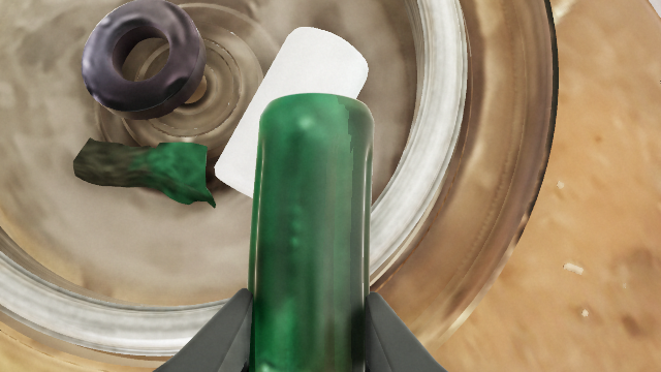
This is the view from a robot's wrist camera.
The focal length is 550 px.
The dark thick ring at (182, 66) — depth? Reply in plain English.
The distance from the camera to the dark thick ring at (182, 66) is 165 millimeters.
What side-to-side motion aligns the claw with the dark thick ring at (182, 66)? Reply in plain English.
The lateral move that lines the hand up with the dark thick ring at (182, 66) is 39 millimeters left.
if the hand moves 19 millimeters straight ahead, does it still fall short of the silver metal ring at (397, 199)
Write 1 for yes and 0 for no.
1
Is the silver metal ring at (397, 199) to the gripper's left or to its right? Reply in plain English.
Horizontally, the silver metal ring at (397, 199) is offset from the gripper to the right.
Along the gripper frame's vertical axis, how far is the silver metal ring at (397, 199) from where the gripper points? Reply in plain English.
In the tool frame, the up-or-down offset from the tool line to the silver metal ring at (397, 199) is 8 millimeters up.
